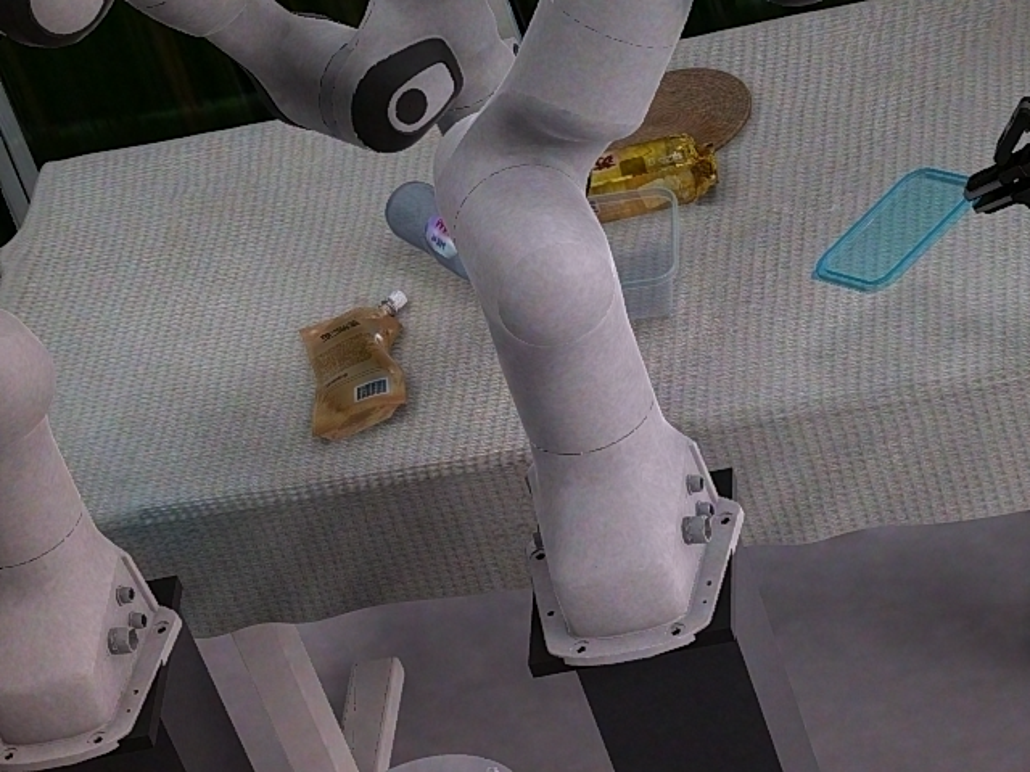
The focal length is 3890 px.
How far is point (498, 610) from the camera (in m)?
4.40
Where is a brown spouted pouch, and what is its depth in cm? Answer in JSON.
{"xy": [341, 377], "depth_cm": 353.4}
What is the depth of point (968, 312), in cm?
338.1
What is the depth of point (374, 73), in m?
3.30
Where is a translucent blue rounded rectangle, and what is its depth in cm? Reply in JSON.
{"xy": [882, 254], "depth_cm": 333.1}
